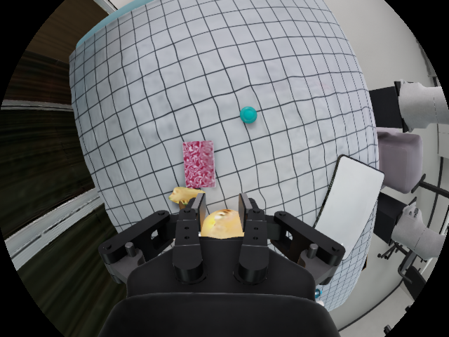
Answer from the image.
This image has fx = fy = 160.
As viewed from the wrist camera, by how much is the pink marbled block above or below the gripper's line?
Up 4 mm

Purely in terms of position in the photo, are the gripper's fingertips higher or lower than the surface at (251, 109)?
Lower

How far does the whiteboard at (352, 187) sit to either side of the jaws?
Right 315 mm

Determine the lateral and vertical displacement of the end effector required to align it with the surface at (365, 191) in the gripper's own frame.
Right 376 mm, then down 58 mm

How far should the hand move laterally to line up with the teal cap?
Right 50 mm

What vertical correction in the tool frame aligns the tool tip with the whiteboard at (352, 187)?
Down 42 mm

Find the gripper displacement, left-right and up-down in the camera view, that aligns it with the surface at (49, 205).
Left 416 mm, then down 64 mm

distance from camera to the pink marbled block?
About 289 mm

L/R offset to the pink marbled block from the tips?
Left 45 mm

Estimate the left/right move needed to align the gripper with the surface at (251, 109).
Right 50 mm

